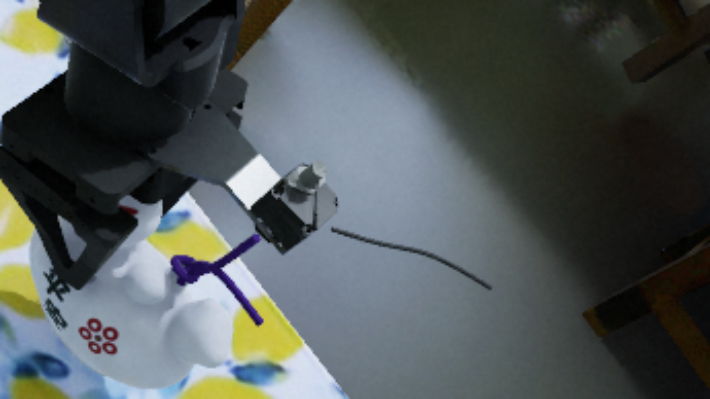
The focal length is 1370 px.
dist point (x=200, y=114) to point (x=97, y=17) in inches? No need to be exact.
3 in
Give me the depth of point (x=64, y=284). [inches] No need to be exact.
26 in
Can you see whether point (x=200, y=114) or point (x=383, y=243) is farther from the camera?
Point (x=383, y=243)
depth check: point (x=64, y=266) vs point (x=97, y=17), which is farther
Point (x=64, y=266)
